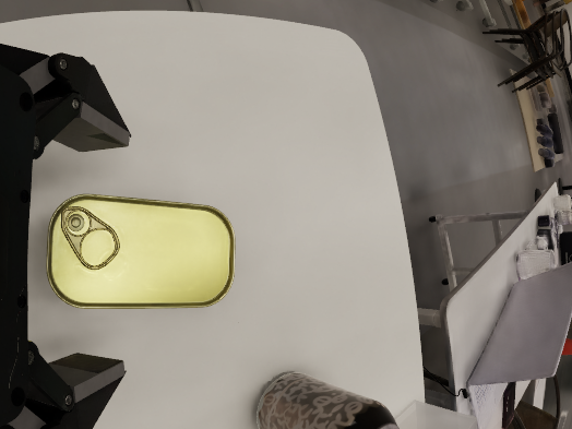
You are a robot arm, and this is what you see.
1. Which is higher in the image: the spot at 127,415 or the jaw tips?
The jaw tips are higher in the image.
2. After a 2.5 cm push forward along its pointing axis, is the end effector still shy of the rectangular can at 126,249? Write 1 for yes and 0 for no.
0
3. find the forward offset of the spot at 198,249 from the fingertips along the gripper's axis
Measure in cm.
4 cm or so.
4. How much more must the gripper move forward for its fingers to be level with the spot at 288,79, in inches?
6 in in the pointing direction.
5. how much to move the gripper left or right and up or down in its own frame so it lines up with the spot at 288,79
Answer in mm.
You'd move 72 mm to the right and 157 mm up.
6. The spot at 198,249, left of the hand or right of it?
Going by the photo, right.
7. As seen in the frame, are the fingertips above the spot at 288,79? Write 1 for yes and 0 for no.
0.
